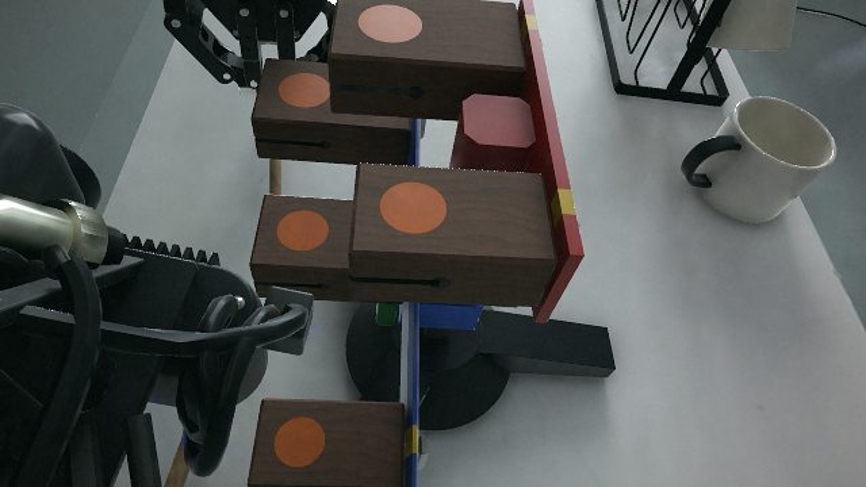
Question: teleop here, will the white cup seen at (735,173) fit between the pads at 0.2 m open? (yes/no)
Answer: Yes.

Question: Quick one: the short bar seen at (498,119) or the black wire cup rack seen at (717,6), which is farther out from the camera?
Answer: The black wire cup rack.

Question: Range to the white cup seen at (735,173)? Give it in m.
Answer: Roughly 0.49 m.

